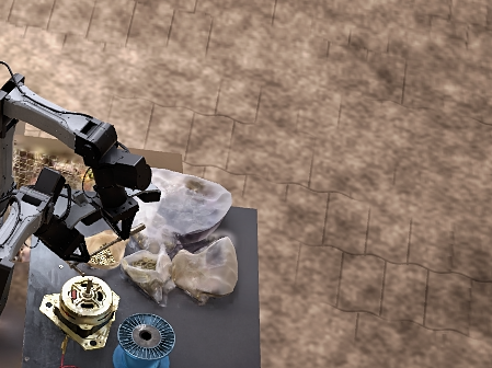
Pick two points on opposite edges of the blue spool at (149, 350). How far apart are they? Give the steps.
True span ≈ 10.5 cm
Edges: (119, 343), (167, 354)
Span in the image = √((167 - 119)² + (354 - 343)²) = 49 px
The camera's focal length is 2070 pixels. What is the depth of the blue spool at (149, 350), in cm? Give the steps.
Distance = focal length × true span / span in the image = 2070 × 10.5 / 49 = 443.6 cm
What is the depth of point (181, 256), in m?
4.677
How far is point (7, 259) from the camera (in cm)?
406.3
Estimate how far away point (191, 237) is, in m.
4.706
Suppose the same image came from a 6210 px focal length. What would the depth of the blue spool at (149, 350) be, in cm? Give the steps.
Distance = focal length × true span / span in the image = 6210 × 10.5 / 49 = 1330.7 cm
